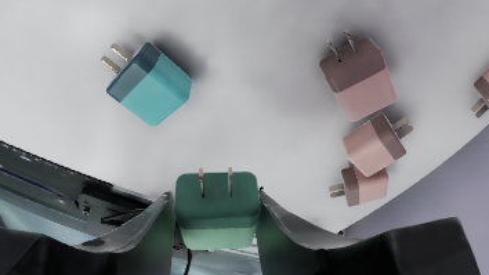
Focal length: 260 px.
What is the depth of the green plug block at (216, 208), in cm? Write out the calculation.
Physical span ≈ 4.0 cm
Edge pixels: (174, 210), (260, 206)
Span in pixels = √((260 − 174)² + (210 − 206)²) = 86 px
Distance from the camera = focal length × physical span ÷ span in pixels = 260 × 4.0 ÷ 86 = 12.1 cm
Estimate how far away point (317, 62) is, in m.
0.16
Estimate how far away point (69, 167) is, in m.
0.27
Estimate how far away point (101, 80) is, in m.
0.18
